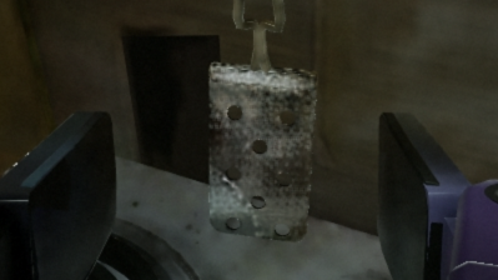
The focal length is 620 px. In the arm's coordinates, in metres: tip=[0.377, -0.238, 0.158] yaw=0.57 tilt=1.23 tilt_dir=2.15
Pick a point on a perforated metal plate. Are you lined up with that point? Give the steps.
Perforated metal plate: at (285, 85)
Where the gripper would land, going straight down: below the image
Error right in the image ≈ 0.008 m
Error up in the image ≈ 0.041 m
Image right, in the arm's axes = (cos(yaw), sin(yaw)) = (cos(0.57), sin(0.57)) = (0.842, 0.540)
Image up, in the arm's axes = (-sin(yaw), cos(yaw)) = (-0.540, 0.842)
Move = error right * image right + error up * image up = 0.008 * (0.842, 0.540) + 0.041 * (-0.540, 0.842) = (-0.015, 0.039) m
Target = tip + move = (0.377, -0.238) + (-0.015, 0.039) = (0.362, -0.199) m
Length of the move = sqrt((-0.015)^2 + 0.039^2) = 0.042 m
Lined up (within 0.02 m)? 0.042 >= 0.02, so no
